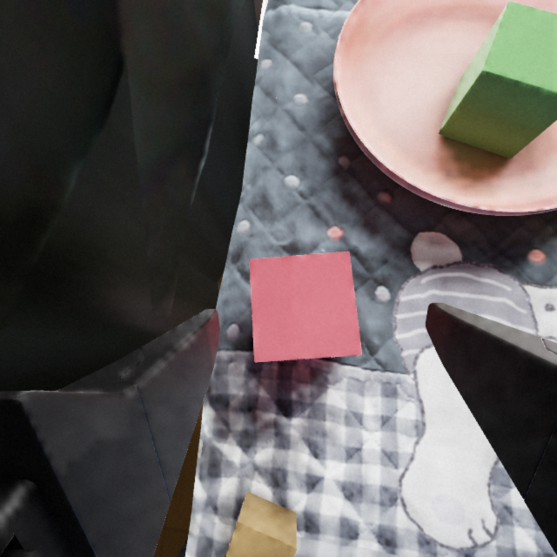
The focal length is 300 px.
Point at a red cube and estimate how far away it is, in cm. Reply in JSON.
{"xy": [325, 325], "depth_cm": 14.0}
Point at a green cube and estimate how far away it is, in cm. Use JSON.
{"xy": [512, 118], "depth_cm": 17.3}
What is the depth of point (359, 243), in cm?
19.8
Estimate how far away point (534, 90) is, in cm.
15.5
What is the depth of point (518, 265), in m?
0.190
